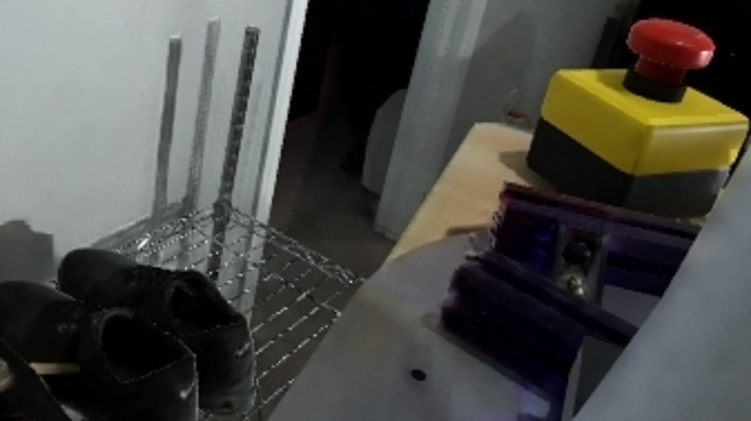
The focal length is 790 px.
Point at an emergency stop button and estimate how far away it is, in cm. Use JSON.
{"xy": [591, 123], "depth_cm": 38.3}
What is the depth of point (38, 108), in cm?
98.1
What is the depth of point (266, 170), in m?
1.48
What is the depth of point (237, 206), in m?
1.47
